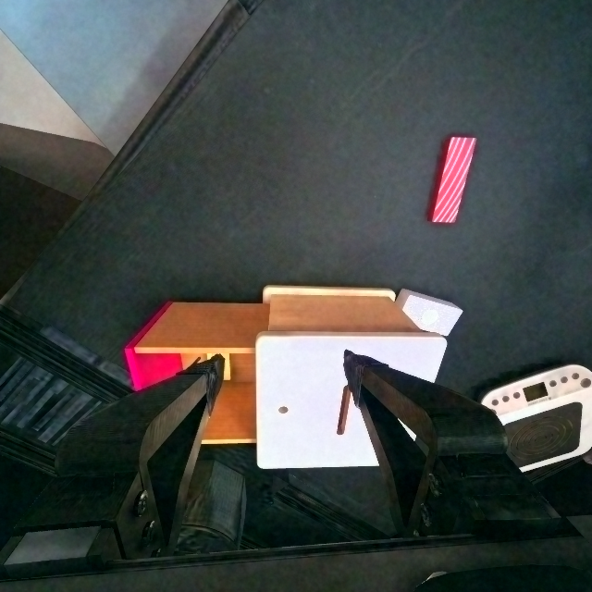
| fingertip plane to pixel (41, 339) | 6.0 inches. |
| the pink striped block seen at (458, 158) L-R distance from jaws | 6.6 inches right. |
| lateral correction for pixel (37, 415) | 12.9 inches left. |
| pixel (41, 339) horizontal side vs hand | Left. |
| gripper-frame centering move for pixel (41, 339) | 10.8 inches left, 2.8 inches down. |
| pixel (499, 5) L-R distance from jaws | 7.1 inches right. |
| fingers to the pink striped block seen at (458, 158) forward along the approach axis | 5.5 inches. |
